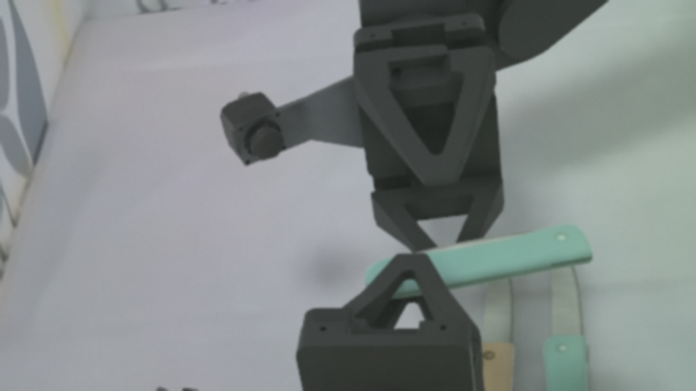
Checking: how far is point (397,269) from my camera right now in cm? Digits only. 56.3
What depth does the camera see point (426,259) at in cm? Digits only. 56.8
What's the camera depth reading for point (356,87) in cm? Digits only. 61.6
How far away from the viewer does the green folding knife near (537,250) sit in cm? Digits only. 57.0
